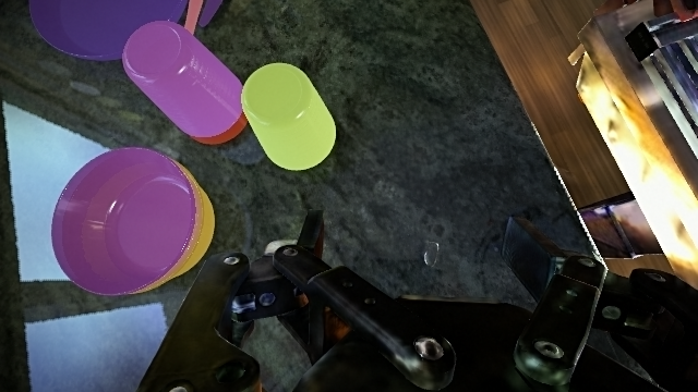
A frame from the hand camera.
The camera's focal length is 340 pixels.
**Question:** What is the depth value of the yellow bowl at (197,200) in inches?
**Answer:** roughly 10.9 inches

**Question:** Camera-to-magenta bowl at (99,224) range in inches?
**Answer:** roughly 12.1 inches

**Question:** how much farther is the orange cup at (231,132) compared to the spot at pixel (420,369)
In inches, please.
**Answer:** roughly 10.7 inches

